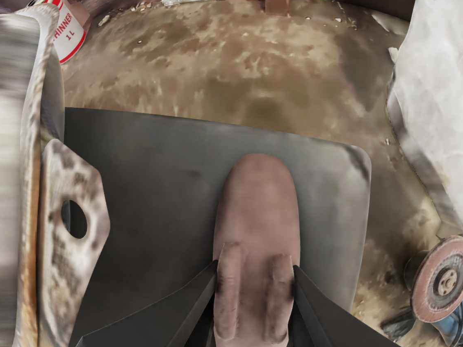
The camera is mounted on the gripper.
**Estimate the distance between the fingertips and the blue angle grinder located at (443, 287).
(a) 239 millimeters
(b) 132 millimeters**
(a) 239 millimeters

